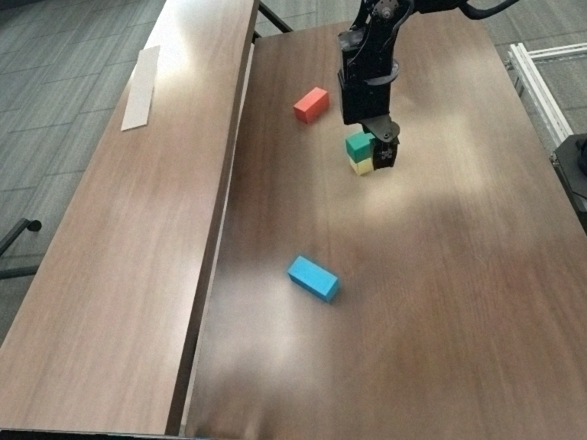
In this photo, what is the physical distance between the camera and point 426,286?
42.2 centimetres

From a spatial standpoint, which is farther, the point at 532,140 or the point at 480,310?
the point at 532,140

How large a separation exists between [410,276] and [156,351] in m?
0.297

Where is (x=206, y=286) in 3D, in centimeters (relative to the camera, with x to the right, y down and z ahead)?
(-8.9, 6.9, 36.0)

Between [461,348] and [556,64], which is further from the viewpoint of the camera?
[556,64]

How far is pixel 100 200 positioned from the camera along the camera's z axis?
1.433ft

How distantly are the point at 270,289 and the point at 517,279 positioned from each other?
0.971 ft

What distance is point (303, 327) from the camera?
0.426 metres

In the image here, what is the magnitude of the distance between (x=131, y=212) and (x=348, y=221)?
28.1 centimetres

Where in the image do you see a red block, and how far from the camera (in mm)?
(312, 110), 611 mm

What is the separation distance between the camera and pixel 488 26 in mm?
1806

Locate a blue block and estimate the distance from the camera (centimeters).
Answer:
(317,285), 42.3 centimeters

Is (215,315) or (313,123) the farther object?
(313,123)

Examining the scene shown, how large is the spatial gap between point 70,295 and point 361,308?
32.3cm

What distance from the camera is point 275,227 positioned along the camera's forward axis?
51.5cm

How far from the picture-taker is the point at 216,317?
457mm

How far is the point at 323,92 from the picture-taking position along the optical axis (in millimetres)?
615

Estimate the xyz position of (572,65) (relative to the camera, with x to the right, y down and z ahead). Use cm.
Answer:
(122.7, -68.0, 153.7)

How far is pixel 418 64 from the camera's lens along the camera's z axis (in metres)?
0.647
